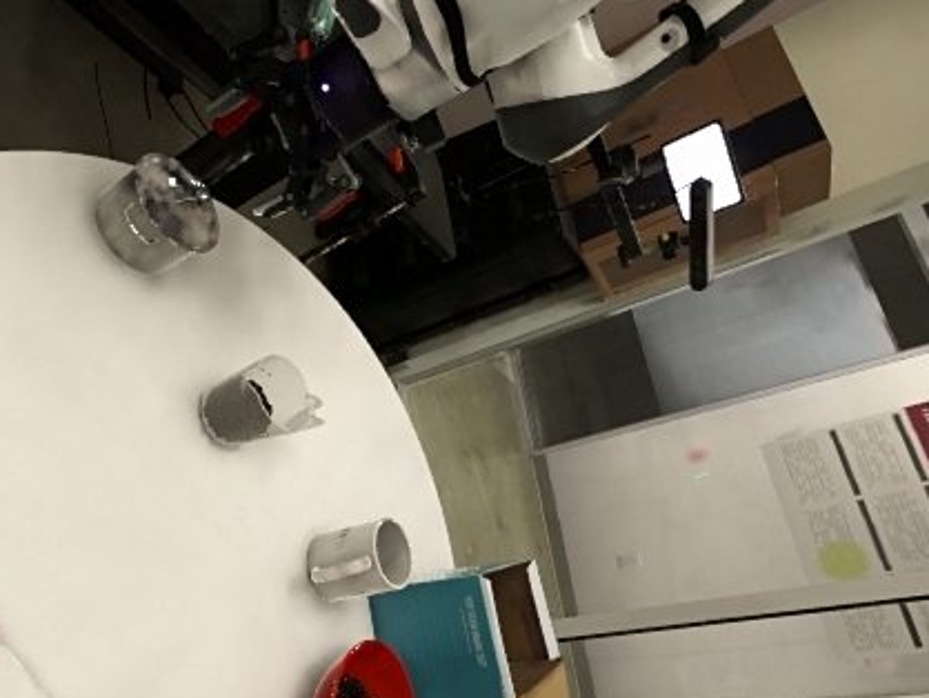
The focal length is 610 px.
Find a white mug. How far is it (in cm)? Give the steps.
Position in the image: (372, 543)
Edges: (306, 569), (410, 550)
Size in pixels = √((410 - 306)² + (569 - 550)²) = 106 px
Actual size ≈ 12.3 cm
Distance from the camera = focal length × actual size / size in pixels = 610 × 12.3 / 106 = 70.8 cm
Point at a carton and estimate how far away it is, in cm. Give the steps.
Position in the image: (758, 72)
Edges: (754, 33), (813, 203)
Size in pixels = √((813 - 754)² + (203 - 33)²) = 180 px
Actual size ≈ 53.4 cm
Distance from the camera = focal length × actual size / size in pixels = 610 × 53.4 / 180 = 181.0 cm
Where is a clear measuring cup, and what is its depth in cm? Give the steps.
Position in the image: (247, 416)
Edges: (209, 432), (306, 384)
Size in pixels = √((306 - 209)² + (432 - 384)²) = 108 px
Actual size ≈ 11.2 cm
Distance from the camera = focal length × actual size / size in pixels = 610 × 11.2 / 108 = 63.3 cm
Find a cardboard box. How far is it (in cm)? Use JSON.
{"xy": [472, 663], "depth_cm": 71.3}
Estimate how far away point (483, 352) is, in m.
2.400
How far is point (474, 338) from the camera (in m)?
2.436
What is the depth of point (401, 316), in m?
2.166
